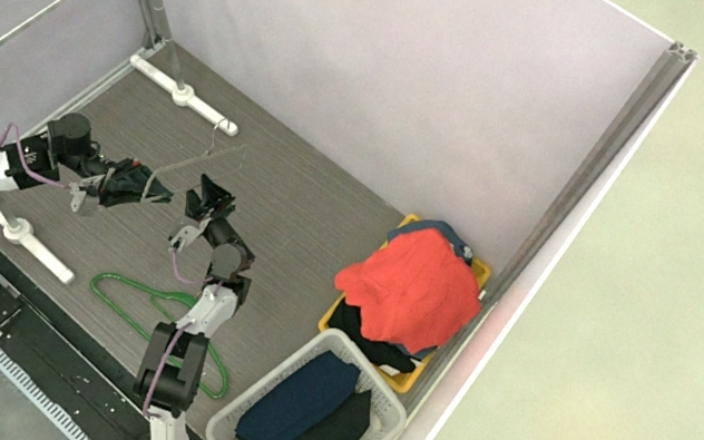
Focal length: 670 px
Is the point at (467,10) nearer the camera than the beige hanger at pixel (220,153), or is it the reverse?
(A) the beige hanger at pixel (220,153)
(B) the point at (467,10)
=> B
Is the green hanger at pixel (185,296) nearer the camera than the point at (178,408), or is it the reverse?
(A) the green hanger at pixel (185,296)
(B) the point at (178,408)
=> B
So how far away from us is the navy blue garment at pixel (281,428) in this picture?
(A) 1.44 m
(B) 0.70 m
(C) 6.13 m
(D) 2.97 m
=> A
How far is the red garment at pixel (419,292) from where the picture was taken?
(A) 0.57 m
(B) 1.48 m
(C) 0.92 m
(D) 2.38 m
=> B
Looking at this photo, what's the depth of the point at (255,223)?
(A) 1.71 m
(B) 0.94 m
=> A
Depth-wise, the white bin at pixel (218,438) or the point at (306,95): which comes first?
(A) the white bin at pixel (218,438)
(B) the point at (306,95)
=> A
